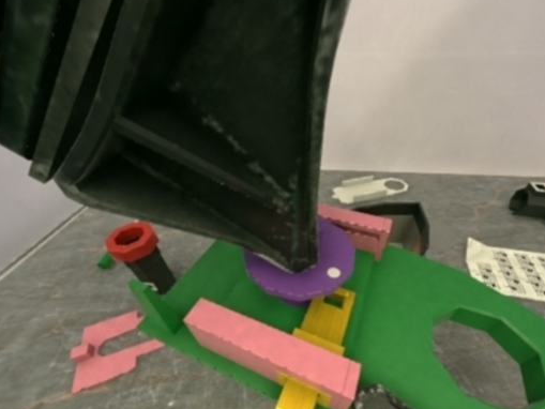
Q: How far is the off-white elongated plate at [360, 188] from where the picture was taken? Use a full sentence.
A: The off-white elongated plate at [360, 188] lies at roughly 0.549 meters from the camera.
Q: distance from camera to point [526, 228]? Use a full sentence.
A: The distance between the lens and point [526, 228] is 0.406 meters.
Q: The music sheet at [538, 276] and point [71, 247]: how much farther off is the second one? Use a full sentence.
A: Along the optical axis, point [71, 247] lies beyond the music sheet at [538, 276] by 0.149 meters.
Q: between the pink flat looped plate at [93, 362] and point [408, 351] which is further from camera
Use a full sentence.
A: In this photo, of the pink flat looped plate at [93, 362] and point [408, 351], the more distant one is the pink flat looped plate at [93, 362].
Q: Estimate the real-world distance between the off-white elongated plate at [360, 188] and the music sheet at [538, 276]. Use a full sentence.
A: Measured in 3D, the distance from the off-white elongated plate at [360, 188] to the music sheet at [538, 276] is 0.331 meters.
